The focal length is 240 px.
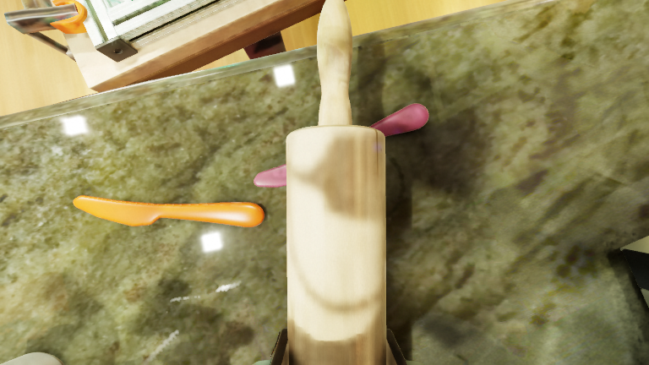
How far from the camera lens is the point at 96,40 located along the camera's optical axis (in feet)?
1.13

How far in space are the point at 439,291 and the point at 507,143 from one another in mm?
151

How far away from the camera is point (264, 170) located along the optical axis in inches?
8.69

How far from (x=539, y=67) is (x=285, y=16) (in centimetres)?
38.6

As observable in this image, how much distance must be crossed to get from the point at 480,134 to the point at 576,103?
0.10m

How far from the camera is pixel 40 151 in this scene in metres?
0.22

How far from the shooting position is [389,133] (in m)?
0.22

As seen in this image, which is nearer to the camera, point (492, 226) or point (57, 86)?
point (492, 226)

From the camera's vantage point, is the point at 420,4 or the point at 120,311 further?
the point at 420,4

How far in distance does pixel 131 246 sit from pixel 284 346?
176 mm

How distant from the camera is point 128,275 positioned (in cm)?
21.8

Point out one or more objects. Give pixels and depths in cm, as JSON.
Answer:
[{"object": "orange knife", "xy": [107, 207], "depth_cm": 21.6}, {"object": "rolling pin", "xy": [349, 278], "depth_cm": 12.6}, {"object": "pink knife", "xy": [398, 123], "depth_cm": 21.4}]

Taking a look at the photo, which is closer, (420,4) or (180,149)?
(180,149)

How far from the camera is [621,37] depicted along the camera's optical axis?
224mm

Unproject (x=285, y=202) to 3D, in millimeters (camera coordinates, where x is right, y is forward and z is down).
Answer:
(-36, 220, 18)

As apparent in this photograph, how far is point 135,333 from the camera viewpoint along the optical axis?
21.8 centimetres

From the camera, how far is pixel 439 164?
0.726 ft

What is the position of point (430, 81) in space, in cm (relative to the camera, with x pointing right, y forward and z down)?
(9.9, 22.3, -9.4)
